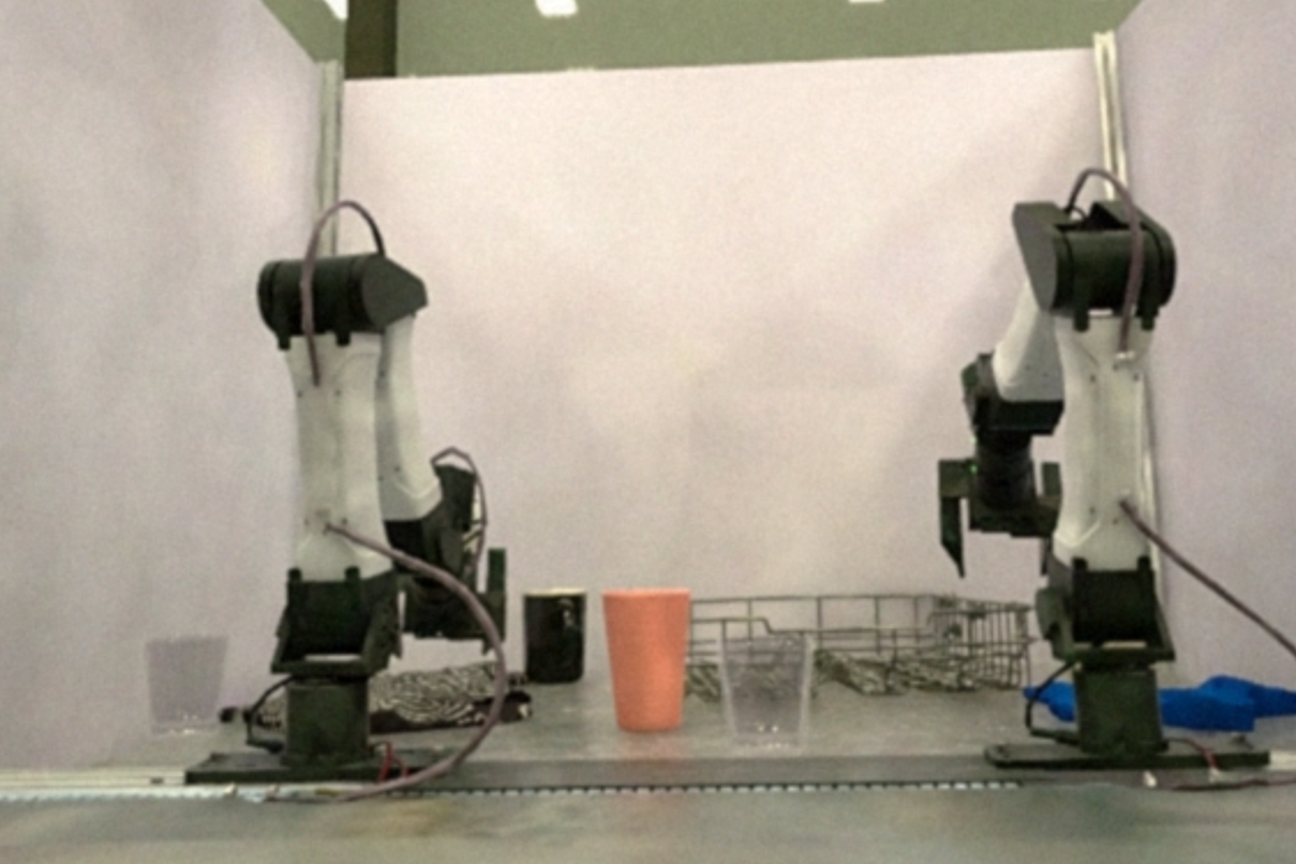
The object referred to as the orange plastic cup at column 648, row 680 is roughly 13.4 centimeters long.
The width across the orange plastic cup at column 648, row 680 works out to 7.4 centimeters.
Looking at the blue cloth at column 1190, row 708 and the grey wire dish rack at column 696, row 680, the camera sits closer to the blue cloth.
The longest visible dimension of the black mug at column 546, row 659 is 12.1 centimeters.
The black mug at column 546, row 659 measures 8.2 centimeters across.
